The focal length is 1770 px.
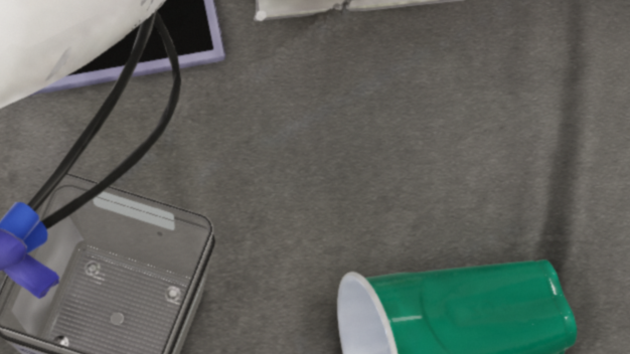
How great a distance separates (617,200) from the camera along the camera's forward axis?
1125 millimetres

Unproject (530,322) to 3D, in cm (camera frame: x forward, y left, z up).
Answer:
(102.4, -12.5, -8.4)

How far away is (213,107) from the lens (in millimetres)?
1151

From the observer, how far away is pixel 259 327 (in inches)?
42.84

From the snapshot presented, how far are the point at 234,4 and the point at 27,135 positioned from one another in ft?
0.538

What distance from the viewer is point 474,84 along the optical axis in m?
1.159

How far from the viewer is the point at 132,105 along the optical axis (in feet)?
3.785

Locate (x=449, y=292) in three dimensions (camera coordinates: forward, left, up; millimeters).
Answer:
(1017, -77, -66)

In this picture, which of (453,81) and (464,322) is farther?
(453,81)

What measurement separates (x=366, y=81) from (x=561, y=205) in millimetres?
151

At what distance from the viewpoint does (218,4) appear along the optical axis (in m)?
1.183

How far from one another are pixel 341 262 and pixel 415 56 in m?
0.154

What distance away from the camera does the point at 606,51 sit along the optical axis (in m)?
1.169

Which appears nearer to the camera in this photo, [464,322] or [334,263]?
[464,322]

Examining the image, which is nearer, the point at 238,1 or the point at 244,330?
the point at 244,330

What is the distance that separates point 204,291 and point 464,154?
190mm

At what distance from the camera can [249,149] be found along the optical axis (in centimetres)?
114.0
